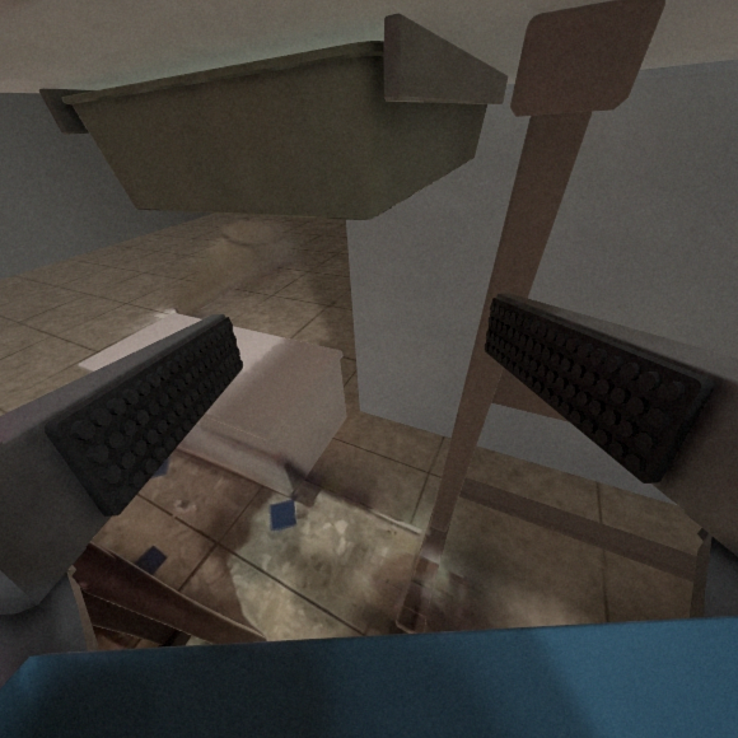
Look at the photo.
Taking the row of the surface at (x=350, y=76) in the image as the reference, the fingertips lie below it.
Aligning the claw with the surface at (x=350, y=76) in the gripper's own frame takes 0.1 inches left and 3.4 inches up.
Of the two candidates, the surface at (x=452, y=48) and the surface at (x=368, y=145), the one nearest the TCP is the surface at (x=368, y=145).
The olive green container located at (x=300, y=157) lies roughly 3.6 inches from the fingertips.
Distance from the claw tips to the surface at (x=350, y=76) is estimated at 3.7 inches.
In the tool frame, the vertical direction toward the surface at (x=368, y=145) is up.
